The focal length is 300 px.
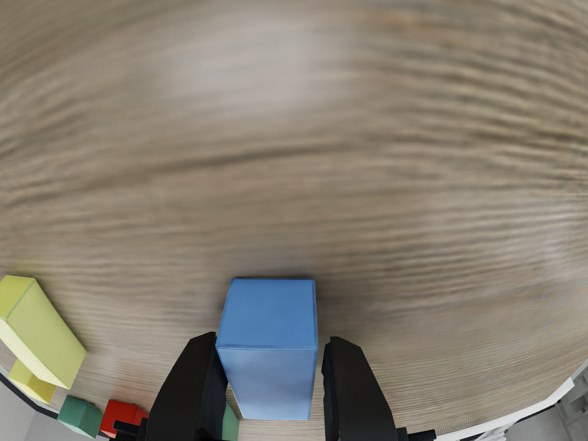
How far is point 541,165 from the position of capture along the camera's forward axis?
0.076m

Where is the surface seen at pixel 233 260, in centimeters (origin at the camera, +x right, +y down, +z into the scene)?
(-2.0, 1.3, 9.7)

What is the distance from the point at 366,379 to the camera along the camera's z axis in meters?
0.082

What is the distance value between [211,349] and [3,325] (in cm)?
10.6

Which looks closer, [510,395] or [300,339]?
[300,339]

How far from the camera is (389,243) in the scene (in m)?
0.093

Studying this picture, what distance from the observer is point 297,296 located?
9.3 centimetres

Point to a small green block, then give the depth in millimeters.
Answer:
(78, 420), 175 millimeters

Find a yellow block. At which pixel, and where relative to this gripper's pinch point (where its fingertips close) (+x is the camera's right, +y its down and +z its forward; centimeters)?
[55, 355], offset (-11.7, 2.2, 0.6)

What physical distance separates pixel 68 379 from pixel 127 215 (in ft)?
0.382

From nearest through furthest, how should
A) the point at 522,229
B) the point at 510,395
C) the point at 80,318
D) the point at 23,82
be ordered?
1. the point at 23,82
2. the point at 522,229
3. the point at 80,318
4. the point at 510,395

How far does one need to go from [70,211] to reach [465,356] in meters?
0.198

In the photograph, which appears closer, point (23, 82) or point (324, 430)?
point (23, 82)

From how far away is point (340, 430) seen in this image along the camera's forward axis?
0.219 ft

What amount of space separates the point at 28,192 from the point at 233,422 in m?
0.175

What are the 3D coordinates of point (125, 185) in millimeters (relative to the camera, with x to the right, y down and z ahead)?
(-52, -11, 82)

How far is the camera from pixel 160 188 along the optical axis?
0.083m

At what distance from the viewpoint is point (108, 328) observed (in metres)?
0.123

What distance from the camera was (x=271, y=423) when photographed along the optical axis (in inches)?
7.15

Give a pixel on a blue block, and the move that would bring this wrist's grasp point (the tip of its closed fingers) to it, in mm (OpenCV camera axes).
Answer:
[274,310], offset (1, -21, -17)
